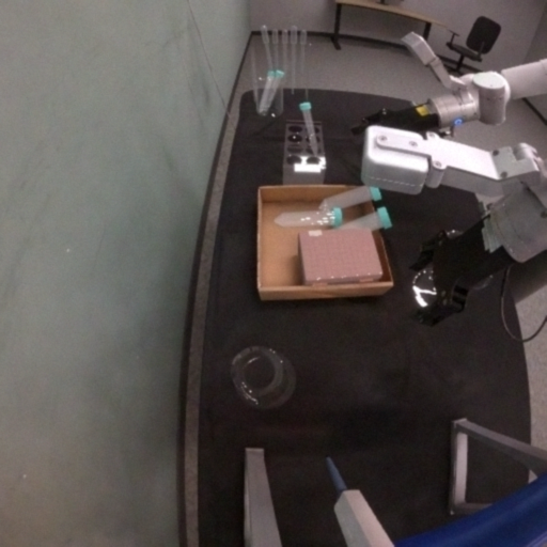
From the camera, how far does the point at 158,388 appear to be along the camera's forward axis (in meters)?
0.784

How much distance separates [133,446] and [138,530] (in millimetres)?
283

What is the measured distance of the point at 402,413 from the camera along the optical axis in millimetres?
334

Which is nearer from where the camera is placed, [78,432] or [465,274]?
[465,274]

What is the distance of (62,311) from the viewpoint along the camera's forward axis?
383 millimetres

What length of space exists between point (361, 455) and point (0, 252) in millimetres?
585

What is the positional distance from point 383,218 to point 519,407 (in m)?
0.444

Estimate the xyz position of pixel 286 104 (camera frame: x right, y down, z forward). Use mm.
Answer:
(38, -483, 672)

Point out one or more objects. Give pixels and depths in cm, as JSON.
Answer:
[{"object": "tall clear rack", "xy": [295, 98], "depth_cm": 66.6}, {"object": "pink pipette tip box", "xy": [353, 259], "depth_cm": 38.3}, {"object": "clear test tube rack", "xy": [305, 167], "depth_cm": 44.4}, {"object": "clear conical flask", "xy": [256, 375], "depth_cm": 30.8}, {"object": "large test tube", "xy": [365, 222], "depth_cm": 41.2}]

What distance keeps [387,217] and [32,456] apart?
27.32 inches

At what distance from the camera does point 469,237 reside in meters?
0.208

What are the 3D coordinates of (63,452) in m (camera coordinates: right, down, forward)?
(-0.381, 0.325, 0.311)

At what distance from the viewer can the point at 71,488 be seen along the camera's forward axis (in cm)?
29.3

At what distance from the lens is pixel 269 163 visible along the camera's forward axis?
55.3cm

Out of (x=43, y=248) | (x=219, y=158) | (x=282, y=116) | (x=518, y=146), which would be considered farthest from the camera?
(x=219, y=158)

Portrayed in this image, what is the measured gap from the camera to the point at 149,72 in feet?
1.965

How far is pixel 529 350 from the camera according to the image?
1.009m

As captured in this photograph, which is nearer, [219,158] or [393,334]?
[393,334]
